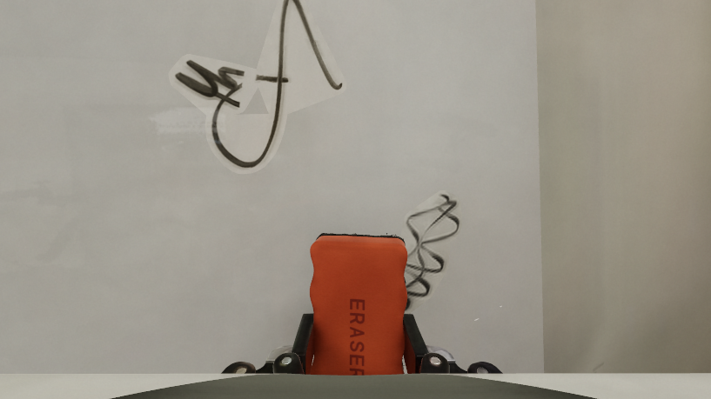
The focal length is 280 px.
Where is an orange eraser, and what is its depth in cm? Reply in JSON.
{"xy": [371, 335], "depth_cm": 15.9}
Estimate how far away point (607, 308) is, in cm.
49.5
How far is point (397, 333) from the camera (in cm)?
15.7
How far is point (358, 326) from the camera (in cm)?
16.0
